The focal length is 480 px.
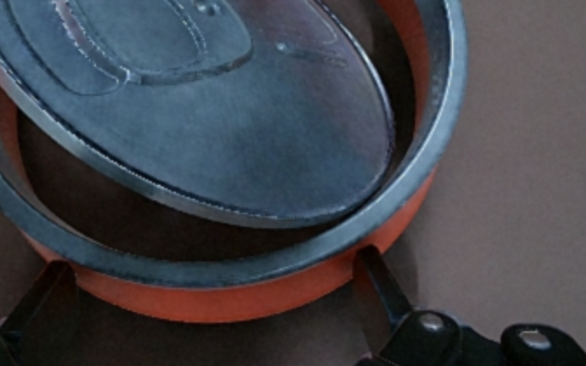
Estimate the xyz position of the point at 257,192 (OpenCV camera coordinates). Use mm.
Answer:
(-10, 1, 118)

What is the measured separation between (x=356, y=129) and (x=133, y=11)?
7.9 centimetres

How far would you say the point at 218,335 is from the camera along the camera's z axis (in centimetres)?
17.6

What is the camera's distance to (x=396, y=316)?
12.3 cm

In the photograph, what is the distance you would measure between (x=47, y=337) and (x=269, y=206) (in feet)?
0.229

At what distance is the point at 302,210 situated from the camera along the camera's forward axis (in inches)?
4.89

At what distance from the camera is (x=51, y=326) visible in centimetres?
13.3

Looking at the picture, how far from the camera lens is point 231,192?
4.46 inches

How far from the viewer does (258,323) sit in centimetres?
17.9

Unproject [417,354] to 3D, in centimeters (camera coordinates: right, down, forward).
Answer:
(2.3, 3.2, 10.7)

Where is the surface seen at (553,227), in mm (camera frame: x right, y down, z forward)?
(94, 13, 199)

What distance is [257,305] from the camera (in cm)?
15.6

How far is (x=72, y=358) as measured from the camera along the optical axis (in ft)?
0.555

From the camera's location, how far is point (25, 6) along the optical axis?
10.7 centimetres

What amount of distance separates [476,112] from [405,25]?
4.7cm
